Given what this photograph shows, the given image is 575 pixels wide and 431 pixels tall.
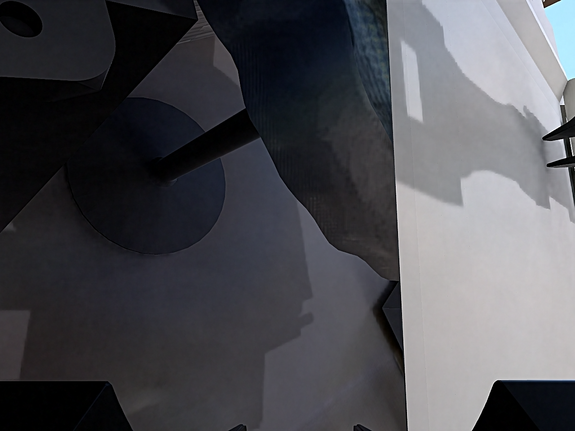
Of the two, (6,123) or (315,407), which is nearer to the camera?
(6,123)

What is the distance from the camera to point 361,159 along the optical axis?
0.20 meters

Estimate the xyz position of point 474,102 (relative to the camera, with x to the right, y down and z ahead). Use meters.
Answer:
(0.121, -0.073, 0.231)

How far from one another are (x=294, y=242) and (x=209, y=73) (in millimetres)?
591

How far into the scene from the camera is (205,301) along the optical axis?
95.0 centimetres

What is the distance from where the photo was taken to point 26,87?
0.202 feet

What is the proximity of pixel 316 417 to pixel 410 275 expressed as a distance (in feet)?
3.92

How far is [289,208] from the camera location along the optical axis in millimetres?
1216

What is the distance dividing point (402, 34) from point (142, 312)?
83.3 centimetres

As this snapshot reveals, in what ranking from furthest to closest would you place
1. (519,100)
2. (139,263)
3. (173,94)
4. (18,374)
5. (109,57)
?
(173,94), (139,263), (18,374), (519,100), (109,57)

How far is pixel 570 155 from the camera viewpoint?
459mm

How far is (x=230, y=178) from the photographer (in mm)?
1067

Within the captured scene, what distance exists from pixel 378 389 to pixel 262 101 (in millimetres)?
1444

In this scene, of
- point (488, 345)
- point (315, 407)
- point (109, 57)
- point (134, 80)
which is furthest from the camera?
point (315, 407)

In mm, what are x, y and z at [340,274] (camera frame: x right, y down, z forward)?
(200, 222, 1349)

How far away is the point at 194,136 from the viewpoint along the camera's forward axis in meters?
0.98

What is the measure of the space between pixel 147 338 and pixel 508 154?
82.0cm

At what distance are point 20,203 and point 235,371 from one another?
0.80 meters

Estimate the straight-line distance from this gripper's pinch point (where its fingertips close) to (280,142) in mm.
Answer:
164

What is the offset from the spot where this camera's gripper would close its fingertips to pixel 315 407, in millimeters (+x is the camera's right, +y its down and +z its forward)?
(84, 535, 1018)

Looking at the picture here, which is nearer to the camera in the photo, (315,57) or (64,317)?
(315,57)

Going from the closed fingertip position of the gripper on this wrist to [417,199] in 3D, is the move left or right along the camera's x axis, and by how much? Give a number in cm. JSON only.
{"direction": "right", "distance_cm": 5.2}

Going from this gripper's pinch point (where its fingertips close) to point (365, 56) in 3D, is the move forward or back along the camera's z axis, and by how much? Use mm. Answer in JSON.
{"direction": "forward", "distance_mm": 38}

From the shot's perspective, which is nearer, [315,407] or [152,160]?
[152,160]

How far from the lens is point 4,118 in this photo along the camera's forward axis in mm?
140

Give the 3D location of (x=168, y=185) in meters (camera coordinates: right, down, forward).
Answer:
(-0.292, -0.074, 0.880)

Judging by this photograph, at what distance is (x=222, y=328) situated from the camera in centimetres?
97.3
